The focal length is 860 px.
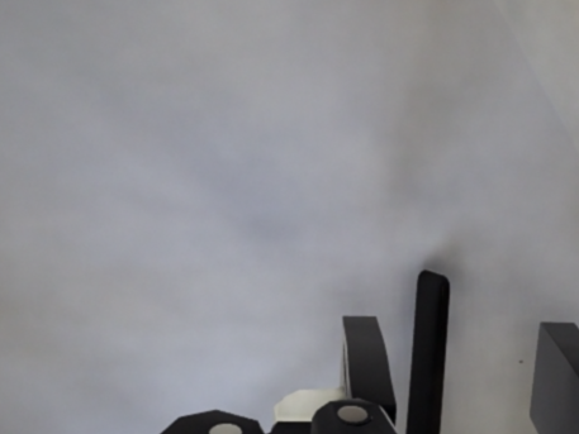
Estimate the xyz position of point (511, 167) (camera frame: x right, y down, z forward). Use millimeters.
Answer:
(42, -9, 164)

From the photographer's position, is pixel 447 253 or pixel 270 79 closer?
pixel 270 79

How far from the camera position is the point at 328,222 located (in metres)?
0.17

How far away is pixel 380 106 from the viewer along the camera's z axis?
6.09 inches

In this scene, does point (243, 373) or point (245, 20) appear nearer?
point (245, 20)

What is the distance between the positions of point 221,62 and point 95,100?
0.02 meters

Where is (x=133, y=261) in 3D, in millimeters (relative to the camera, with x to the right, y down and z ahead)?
(-33, 9, 181)

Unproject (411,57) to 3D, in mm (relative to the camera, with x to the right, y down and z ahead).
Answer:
(21, -28, 148)

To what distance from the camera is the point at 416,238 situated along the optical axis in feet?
0.58

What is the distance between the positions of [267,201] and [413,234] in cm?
3.1

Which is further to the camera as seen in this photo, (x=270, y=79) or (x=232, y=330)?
(x=232, y=330)

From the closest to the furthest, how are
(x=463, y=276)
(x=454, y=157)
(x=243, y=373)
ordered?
1. (x=454, y=157)
2. (x=463, y=276)
3. (x=243, y=373)

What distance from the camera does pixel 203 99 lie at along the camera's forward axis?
154 mm

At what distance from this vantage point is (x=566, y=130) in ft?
0.52

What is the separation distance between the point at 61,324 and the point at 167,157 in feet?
0.18

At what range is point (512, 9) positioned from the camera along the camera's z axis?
142 mm

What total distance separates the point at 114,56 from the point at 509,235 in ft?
0.28

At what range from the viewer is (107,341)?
19.9 cm

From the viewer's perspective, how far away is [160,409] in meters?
0.22

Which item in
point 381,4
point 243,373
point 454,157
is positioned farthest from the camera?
point 243,373

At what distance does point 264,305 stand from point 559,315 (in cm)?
6.6

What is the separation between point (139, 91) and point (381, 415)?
0.07 m

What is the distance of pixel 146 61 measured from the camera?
0.15m
